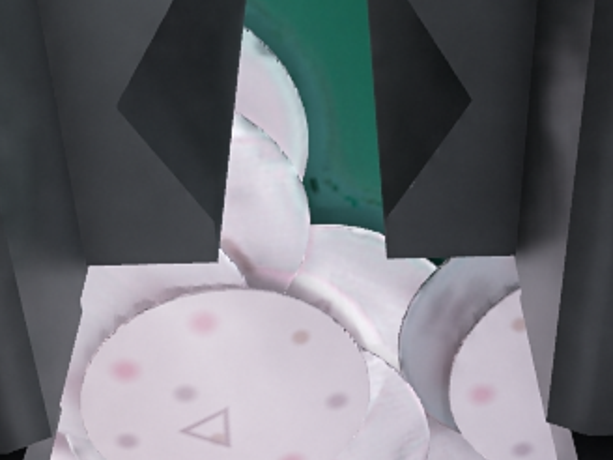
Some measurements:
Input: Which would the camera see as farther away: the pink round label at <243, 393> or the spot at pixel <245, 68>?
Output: The pink round label at <243, 393> is the more distant one.
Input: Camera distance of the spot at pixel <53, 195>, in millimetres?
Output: Depth: 62 mm.
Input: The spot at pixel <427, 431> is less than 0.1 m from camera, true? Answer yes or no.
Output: no
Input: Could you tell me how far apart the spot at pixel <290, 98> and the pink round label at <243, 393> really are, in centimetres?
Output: Roughly 5.5 cm.
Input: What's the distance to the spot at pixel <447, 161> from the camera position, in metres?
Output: It's 0.064 m away.
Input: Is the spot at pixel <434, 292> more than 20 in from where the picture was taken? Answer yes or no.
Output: no
